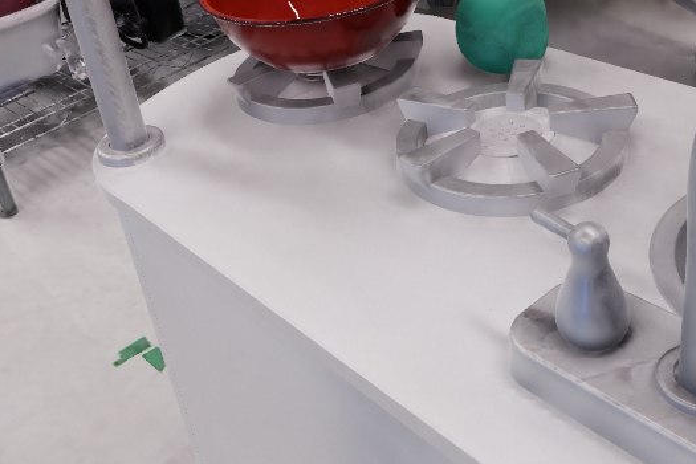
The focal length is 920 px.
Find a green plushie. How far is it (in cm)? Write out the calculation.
Position in the image: (508, 27)
Endpoints: (455, 25), (547, 25)
Size in pixels = 547 - 455 = 92 px
Physical size ≈ 6.1 cm
Depth = focal length × physical size / size in pixels = 920 × 6.1 / 92 = 61.0 cm
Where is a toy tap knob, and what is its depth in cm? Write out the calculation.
Position in the image: (590, 298)
Endpoints: (570, 224), (600, 349)
Size in pixels = √((600 - 570)² + (349 - 224)²) = 129 px
Physical size ≈ 5.0 cm
Depth = focal length × physical size / size in pixels = 920 × 5.0 / 129 = 35.7 cm
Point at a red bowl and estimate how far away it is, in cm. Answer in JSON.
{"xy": [361, 13], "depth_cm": 55.5}
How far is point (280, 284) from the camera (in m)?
0.456
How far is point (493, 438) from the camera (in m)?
0.352
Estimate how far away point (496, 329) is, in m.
0.404
